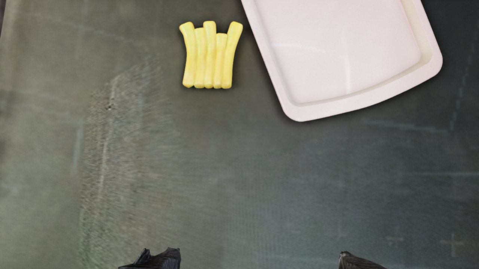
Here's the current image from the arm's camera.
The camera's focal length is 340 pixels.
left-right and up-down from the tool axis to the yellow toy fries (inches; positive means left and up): +1.8, +2.7
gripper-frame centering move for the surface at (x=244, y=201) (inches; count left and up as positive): +0.3, -1.8
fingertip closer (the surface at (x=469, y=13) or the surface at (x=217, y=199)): surface at (x=217, y=199)
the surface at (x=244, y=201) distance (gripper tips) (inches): 5.9
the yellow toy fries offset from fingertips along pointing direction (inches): 6.8
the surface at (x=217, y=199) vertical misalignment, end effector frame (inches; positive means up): -1.8
